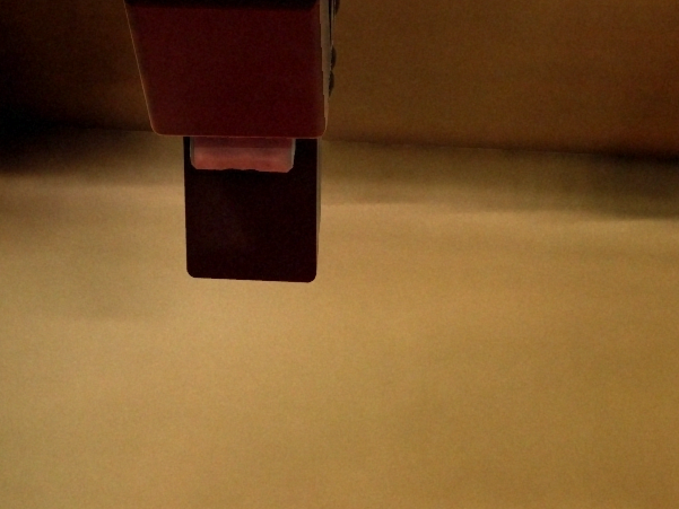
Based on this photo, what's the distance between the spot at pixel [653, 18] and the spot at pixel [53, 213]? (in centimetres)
15.1 cm.
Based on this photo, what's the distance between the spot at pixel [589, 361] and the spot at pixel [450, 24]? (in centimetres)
9.2 cm.
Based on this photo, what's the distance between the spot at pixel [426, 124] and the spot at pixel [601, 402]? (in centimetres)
10.0 cm.
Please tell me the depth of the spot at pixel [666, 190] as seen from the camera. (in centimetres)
61.9 cm.
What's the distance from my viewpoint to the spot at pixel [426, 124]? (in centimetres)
62.7 cm.
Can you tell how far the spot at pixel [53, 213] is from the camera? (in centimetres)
60.9 cm.
